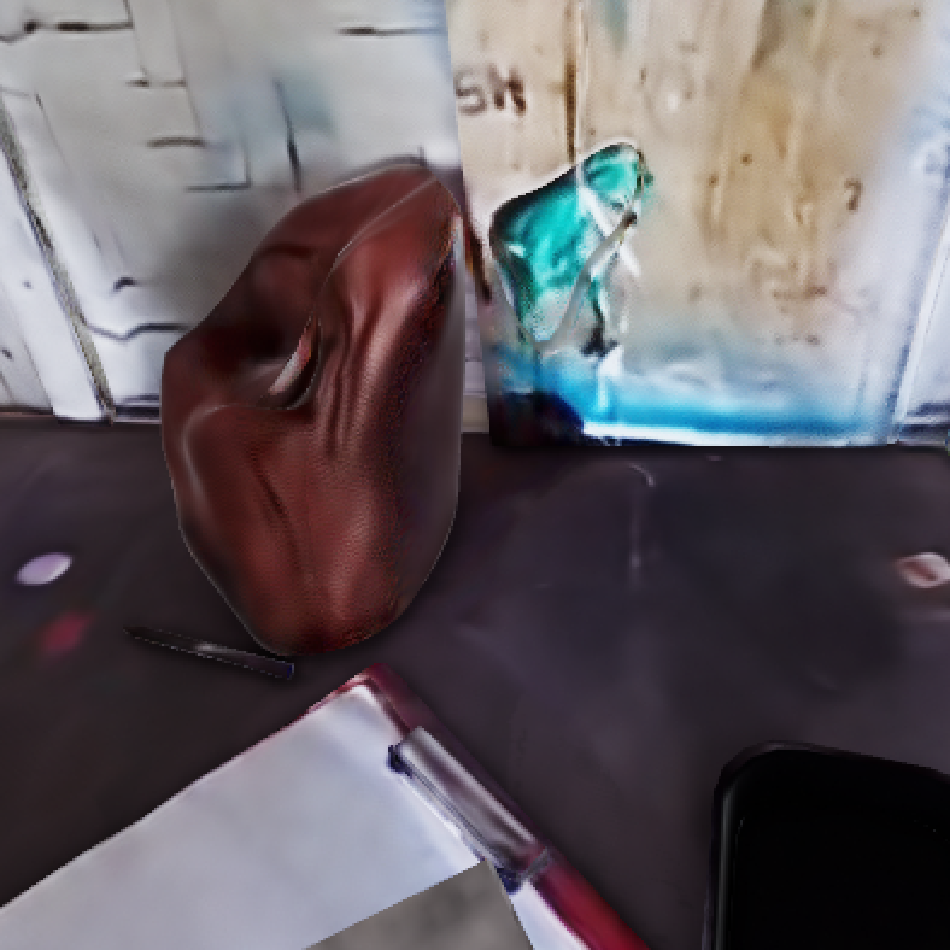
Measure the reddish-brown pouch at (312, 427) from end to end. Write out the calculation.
True size ≈ 28.4 cm
Endpoints: (312, 195), (312, 655)
Size in pixels = 655 - 195 = 460 px
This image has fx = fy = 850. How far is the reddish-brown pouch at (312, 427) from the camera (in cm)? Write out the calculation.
Distance = focal length × true size / size in pixels = 850 × 28.4 / 460 = 52.5 cm
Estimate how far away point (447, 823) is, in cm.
40.3
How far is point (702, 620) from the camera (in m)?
0.525
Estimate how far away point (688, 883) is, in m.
0.394
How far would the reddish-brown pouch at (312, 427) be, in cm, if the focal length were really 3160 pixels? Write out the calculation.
Distance = focal length × true size / size in pixels = 3160 × 28.4 / 460 = 195.1 cm
